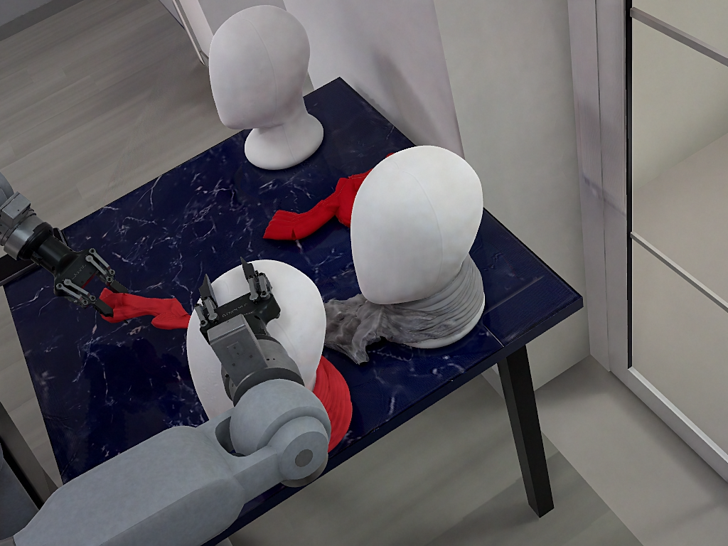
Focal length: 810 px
1. depth from camera for the bright red scarf seen at <306, 225>
Estimated at 1.43 meters.
2. Estimate how far from the lens the spot at <611, 415> is.
It's about 1.91 meters away.
3. From the camera, how far is the spot at <437, 169>?
Roughly 1.06 meters.
4. Could you check which is nearer to the camera, the spot at <234, 517> or the spot at <468, 194>?
The spot at <234, 517> is closest.
5. Need to know if the spot at <424, 28> is further from the camera than the spot at <595, 310>. Yes or no?
No
6. Give the depth of the spot at <34, 229> relative to the camera.
Approximately 1.26 meters.
7. So how far is the bright red scarf seen at <306, 225> from the spot at <595, 310>?
My estimate is 0.79 meters.
